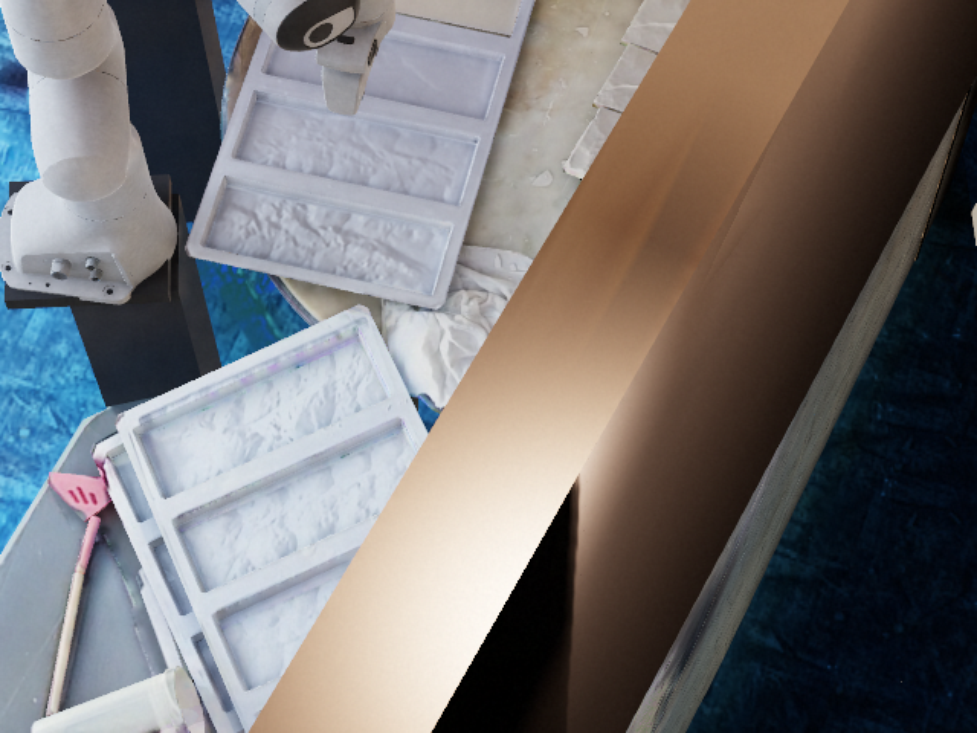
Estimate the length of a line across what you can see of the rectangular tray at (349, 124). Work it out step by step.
Actual size ~ 33.6 cm
Edges: (239, 91), (485, 165)
Apparent size = sqrt((485 - 239)**2 + (165 - 91)**2) = 257 px
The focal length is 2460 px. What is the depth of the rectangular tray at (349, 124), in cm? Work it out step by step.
Depth = focal length * actual size / apparent size = 2460 * 33.6 / 257 = 321.6 cm
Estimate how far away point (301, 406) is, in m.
3.01
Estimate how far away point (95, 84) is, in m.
2.74
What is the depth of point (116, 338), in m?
3.19
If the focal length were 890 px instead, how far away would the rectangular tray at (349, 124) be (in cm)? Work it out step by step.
Depth = focal length * actual size / apparent size = 890 * 33.6 / 257 = 116.4 cm
